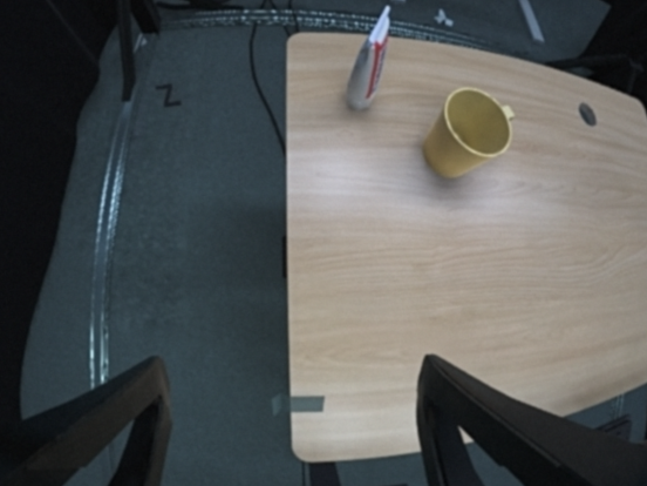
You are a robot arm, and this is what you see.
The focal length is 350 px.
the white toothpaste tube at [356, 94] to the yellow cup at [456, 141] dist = 140 millimeters
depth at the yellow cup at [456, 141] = 346 millimeters
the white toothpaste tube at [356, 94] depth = 407 millimeters
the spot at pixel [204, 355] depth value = 956 millimeters
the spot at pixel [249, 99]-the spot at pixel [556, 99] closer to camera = The spot at pixel [556, 99]
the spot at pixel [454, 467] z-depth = 74 millimeters
